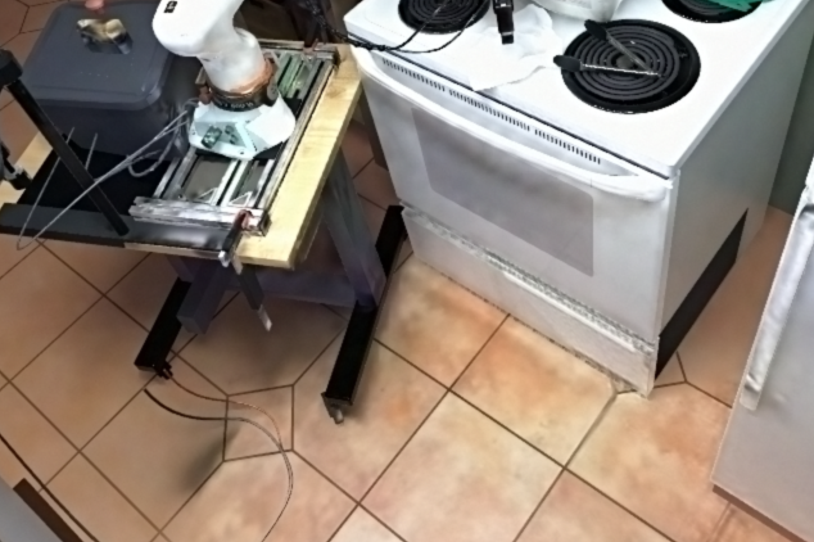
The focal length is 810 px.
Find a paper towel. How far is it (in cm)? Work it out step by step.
Pixel: (528, 54)
Edges: (467, 61), (553, 31)
Span in the image = sqrt((553 - 467)**2 + (61 - 31)**2) = 91 px
Real span ~ 16.9 cm
Depth = focal length * real span / span in the image = 810 * 16.9 / 91 = 150.4 cm
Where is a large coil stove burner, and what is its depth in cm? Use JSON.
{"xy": [631, 84], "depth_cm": 142.7}
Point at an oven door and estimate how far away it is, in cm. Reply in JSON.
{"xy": [538, 207], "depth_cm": 168.5}
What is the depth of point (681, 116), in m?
1.375
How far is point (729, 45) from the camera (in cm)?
146.3
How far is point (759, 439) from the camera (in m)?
1.514
